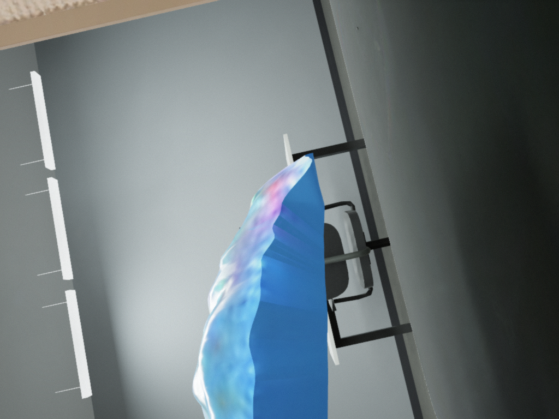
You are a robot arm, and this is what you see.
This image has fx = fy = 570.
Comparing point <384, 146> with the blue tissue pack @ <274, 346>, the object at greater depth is point <384, 146>.
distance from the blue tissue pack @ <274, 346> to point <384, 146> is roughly 36 centimeters
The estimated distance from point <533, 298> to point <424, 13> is 16 centimeters.
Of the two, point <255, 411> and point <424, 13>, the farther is point <424, 13>.
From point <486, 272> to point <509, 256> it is 4 centimeters.
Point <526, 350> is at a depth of 28 centimeters.
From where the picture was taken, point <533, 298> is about 25 centimeters away.
